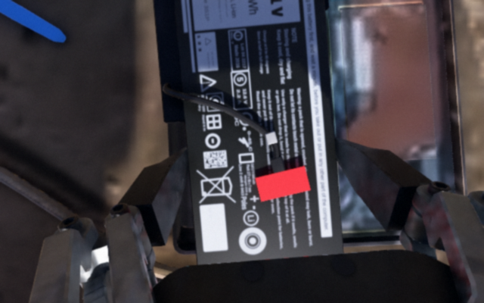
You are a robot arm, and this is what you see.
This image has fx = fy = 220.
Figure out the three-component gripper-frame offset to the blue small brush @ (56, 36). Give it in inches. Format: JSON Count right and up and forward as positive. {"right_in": -6.3, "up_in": 2.3, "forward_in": 3.1}
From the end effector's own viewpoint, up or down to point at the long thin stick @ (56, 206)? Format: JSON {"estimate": "down"}
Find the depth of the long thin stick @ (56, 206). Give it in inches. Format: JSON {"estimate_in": 6.7}
